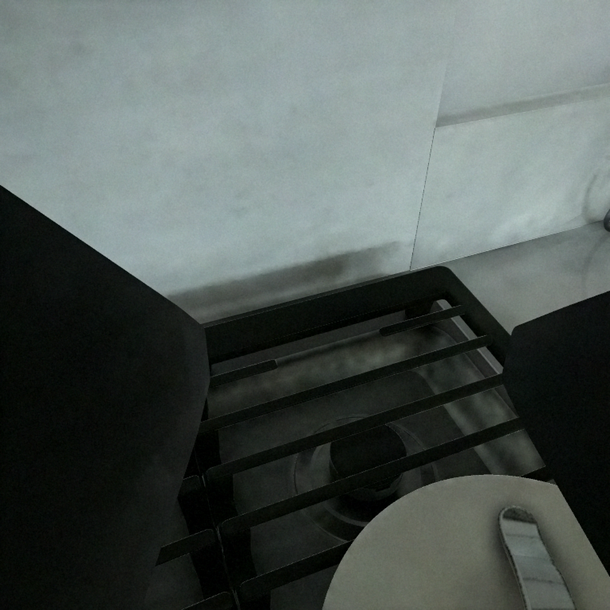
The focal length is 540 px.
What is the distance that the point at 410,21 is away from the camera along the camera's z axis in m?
0.371

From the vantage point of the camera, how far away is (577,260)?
55.1cm

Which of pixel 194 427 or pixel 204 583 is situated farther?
pixel 204 583

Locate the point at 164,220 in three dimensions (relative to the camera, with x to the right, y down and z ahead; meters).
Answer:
(-0.104, -0.063, 0.400)

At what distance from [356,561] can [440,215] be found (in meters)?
0.329

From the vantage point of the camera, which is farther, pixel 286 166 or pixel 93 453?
pixel 286 166

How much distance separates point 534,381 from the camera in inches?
3.28

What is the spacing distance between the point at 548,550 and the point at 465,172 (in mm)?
323

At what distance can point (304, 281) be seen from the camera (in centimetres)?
49.5

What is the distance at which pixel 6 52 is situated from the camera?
29.7 cm

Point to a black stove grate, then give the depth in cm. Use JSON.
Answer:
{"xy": [250, 596], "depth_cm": 27.4}

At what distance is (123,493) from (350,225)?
43.0 cm

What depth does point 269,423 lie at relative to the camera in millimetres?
425

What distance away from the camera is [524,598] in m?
0.233

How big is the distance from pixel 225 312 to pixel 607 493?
432 mm

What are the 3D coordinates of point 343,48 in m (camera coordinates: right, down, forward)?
(0.026, -0.174, 0.366)

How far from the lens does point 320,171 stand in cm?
42.4

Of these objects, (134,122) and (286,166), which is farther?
(286,166)
